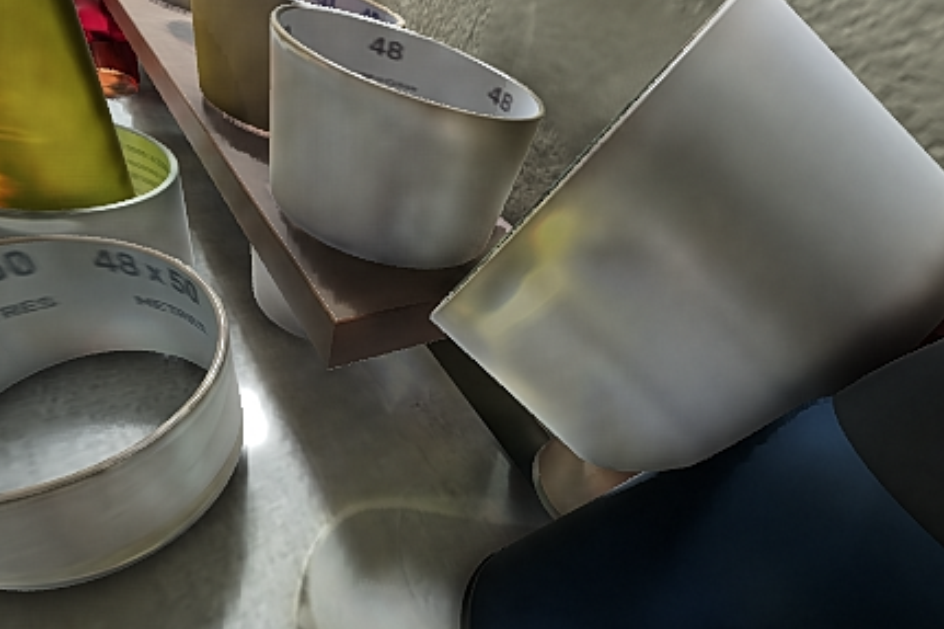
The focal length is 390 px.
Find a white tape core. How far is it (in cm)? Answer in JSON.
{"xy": [382, 139], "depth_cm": 9.3}
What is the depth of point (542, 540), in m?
0.10
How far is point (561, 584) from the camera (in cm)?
8.3
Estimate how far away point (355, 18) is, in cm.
13.2
